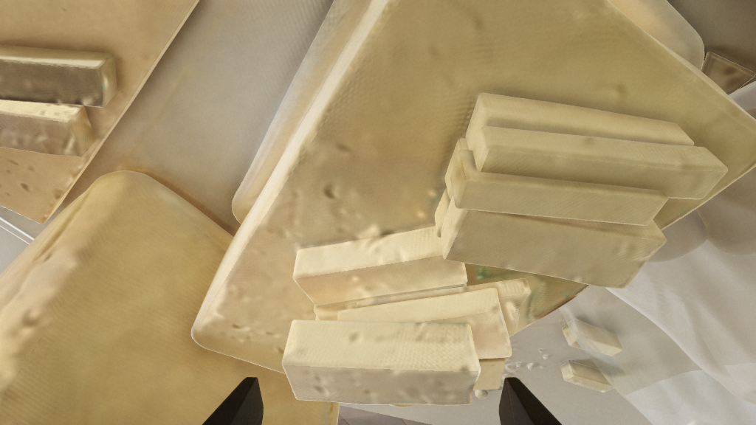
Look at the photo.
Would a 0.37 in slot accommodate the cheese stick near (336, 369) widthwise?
No.
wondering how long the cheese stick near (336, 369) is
2.0 in.
